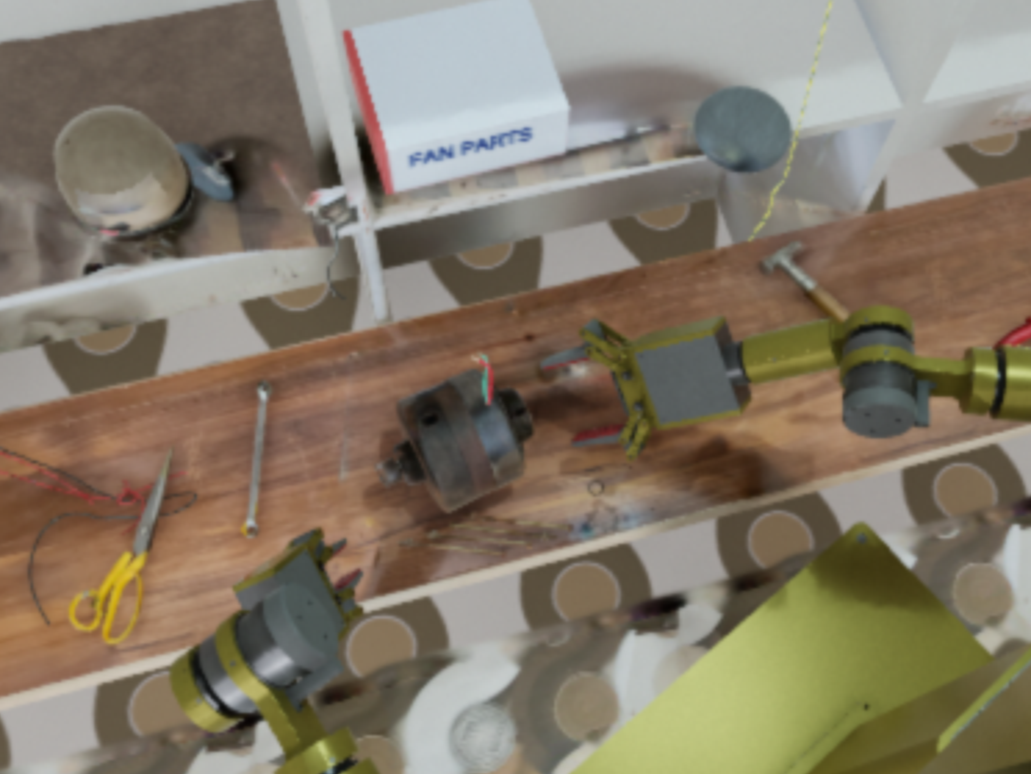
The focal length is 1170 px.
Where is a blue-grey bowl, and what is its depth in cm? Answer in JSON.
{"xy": [735, 120], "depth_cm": 119.9}
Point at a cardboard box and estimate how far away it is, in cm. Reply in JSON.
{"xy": [450, 87], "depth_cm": 115.6}
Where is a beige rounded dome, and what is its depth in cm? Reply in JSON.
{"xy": [137, 201], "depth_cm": 109.7}
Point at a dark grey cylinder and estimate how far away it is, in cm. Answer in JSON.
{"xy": [503, 420], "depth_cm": 119.6}
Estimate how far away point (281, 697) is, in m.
0.816
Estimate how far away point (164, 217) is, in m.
1.138
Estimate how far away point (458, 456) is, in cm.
118.5
